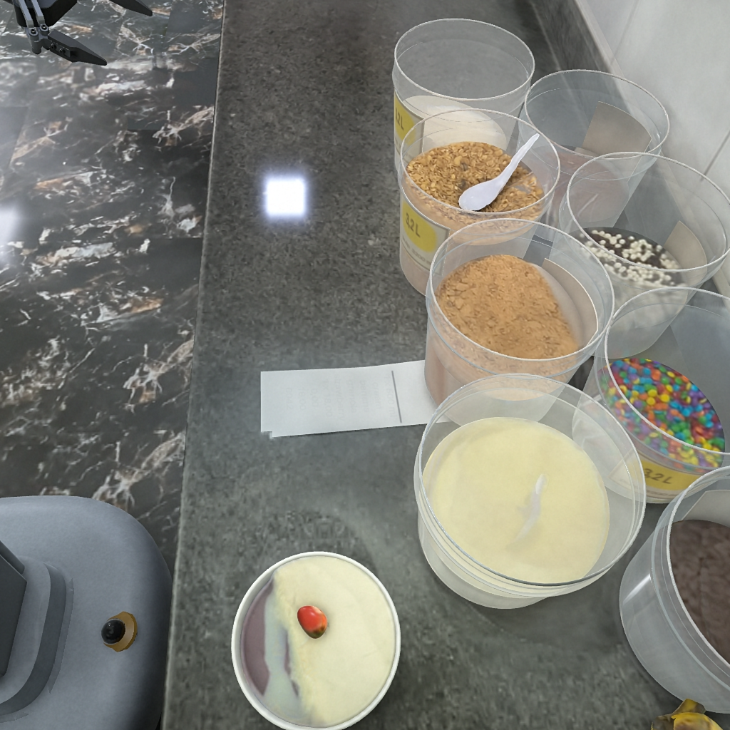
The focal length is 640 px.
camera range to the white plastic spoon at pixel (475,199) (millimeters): 727
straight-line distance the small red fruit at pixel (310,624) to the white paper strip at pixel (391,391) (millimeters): 283
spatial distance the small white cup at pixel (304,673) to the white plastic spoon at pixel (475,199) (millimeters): 513
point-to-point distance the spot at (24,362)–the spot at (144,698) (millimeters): 1019
